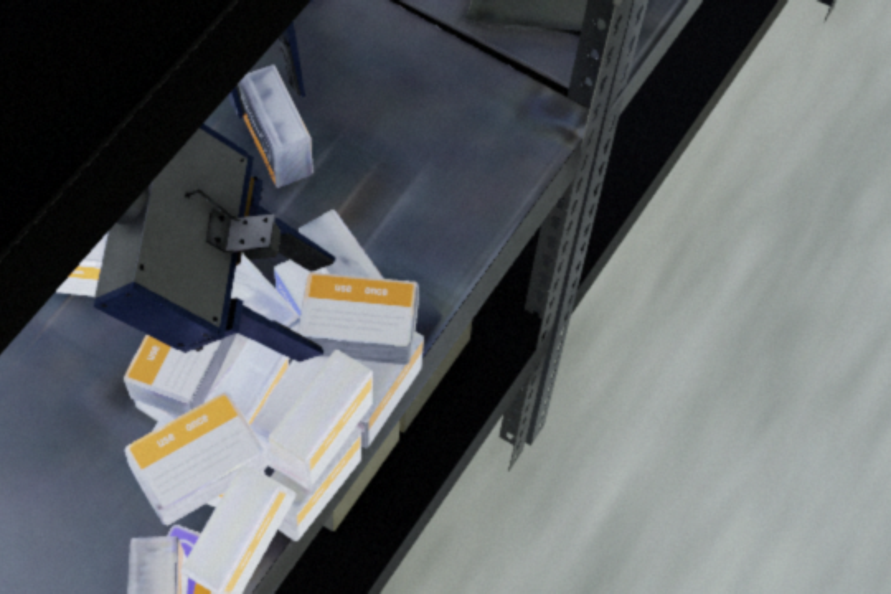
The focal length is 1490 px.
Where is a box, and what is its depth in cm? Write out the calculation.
Position in the image: (377, 330)
Opposite edges: (300, 313), (415, 323)
Apparent size = sqrt((415 - 300)**2 + (323 - 313)**2) = 115 px
Real size ~ 8.8 cm
Depth = focal length * real size / apparent size = 1490 * 8.8 / 115 = 114.0 cm
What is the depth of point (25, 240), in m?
0.57
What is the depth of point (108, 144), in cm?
58.7
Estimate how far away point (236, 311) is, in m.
1.06
